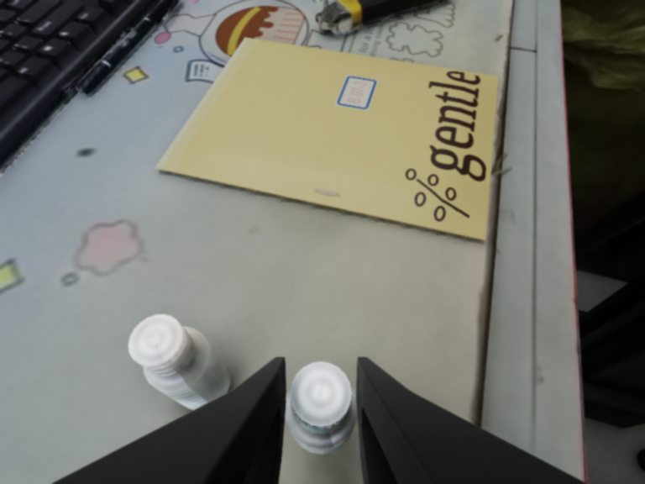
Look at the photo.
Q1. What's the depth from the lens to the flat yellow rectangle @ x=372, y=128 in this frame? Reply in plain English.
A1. 0.251 metres or so.

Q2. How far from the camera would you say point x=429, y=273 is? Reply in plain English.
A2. Estimated at 0.205 metres.

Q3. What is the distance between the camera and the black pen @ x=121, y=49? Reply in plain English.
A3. The black pen @ x=121, y=49 sits about 0.304 metres away.

